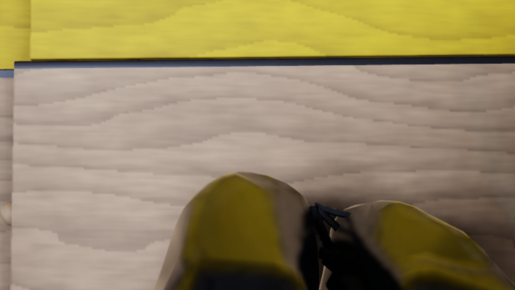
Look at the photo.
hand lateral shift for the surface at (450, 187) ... 2.2 cm right.
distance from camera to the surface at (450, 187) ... 10.8 cm.
